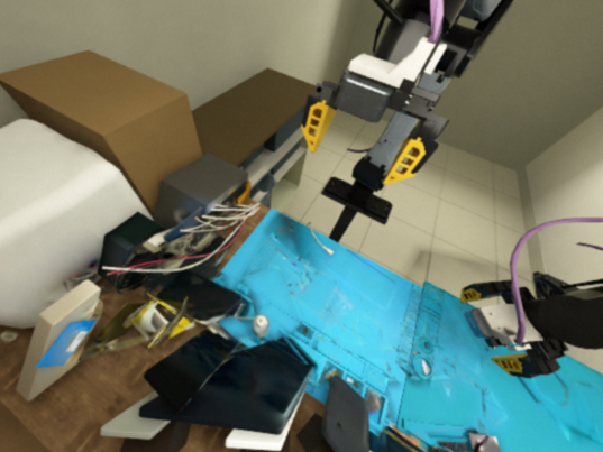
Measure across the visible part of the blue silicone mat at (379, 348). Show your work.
Physical span ~ 17.6 cm
Edges: (325, 326), (409, 361)
Span in pixels = sqrt((409 - 325)**2 + (361 - 326)**2) = 91 px
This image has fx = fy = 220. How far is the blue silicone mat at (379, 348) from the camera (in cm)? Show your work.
Depth = focal length * physical span / span in pixels = 220 * 17.6 / 91 = 42.5 cm
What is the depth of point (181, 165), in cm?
53.7
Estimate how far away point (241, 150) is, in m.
0.81
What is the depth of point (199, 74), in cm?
86.7
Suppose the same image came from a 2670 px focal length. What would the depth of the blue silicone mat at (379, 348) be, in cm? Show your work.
Depth = focal length * physical span / span in pixels = 2670 * 17.6 / 91 = 516.4 cm
